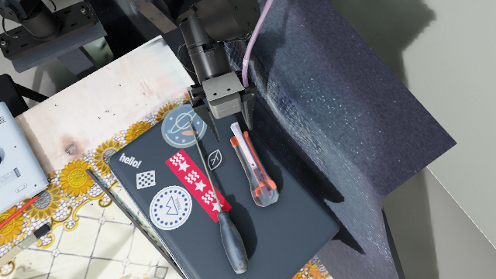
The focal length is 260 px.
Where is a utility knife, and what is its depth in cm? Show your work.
Location: (253, 165)
Edge pixels: (237, 122), (269, 204)
Size in the image = √((269 - 237)² + (204 - 122)²) = 88 px
Physical size ≈ 16.1 cm
Depth = focal length · physical size / size in the image = 260 · 16.1 / 88 = 47.6 cm
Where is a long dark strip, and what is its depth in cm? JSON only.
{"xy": [122, 208], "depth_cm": 51.6}
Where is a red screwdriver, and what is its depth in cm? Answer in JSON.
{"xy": [7, 220], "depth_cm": 49.4}
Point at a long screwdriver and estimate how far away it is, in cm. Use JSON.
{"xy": [236, 242], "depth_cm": 42.3}
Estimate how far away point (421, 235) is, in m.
1.405
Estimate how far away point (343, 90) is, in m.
0.480
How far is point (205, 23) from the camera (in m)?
0.357
